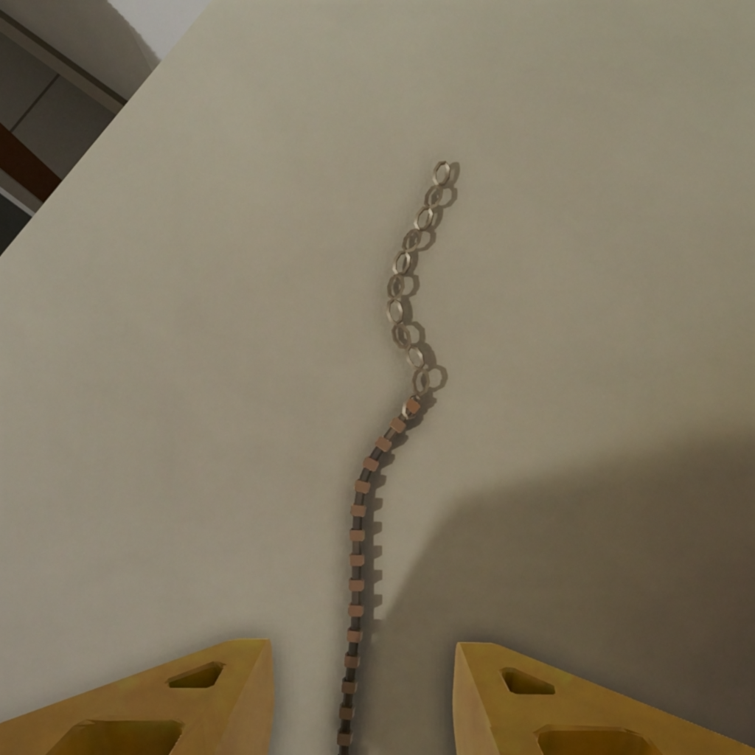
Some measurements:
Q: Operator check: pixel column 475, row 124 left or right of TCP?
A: Right.
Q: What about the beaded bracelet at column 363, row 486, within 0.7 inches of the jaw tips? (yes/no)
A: No.
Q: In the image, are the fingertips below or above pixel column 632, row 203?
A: Below.
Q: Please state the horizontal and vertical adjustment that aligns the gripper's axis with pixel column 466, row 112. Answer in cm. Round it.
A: Right 2 centimetres; up 7 centimetres.
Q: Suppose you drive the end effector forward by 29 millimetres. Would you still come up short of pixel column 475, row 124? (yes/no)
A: Yes.
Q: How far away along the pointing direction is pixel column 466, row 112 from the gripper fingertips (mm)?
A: 63 millimetres.
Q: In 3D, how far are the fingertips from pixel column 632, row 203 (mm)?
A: 90 millimetres.
